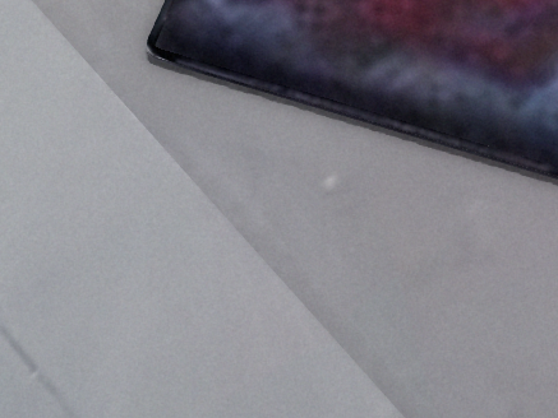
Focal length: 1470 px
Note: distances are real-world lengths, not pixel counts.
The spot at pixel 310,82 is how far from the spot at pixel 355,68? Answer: 2.6 cm
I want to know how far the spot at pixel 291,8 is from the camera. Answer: 83.3 cm
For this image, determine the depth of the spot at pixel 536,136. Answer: 80.8 cm
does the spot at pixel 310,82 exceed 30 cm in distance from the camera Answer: Yes
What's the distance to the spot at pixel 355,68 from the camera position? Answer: 82.1 cm
